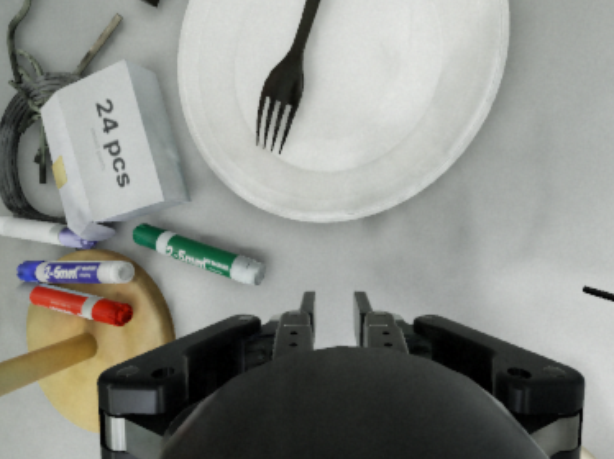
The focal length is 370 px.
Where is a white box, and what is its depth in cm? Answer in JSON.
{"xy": [145, 174], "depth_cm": 28.3}
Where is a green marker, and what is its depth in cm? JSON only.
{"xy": [210, 254], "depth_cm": 28.3}
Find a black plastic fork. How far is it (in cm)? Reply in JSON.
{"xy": [281, 86], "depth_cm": 25.8}
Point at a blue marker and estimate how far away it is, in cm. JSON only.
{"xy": [109, 274], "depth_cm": 29.4}
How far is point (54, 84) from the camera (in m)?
0.340
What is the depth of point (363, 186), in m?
0.246
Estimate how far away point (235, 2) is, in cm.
27.7
